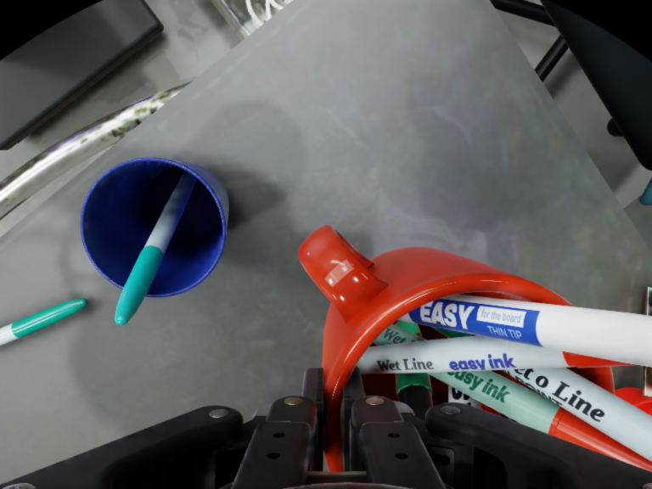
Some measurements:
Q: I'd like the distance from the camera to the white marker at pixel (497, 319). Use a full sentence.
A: The photo places the white marker at pixel (497, 319) at a depth of 0.158 m.
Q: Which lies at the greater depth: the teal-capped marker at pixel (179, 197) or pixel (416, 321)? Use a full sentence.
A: Of the pair the teal-capped marker at pixel (179, 197) and pixel (416, 321), the one farther out is the teal-capped marker at pixel (179, 197).
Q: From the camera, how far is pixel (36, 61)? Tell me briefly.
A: The distance between the lens and pixel (36, 61) is 1.032 m.
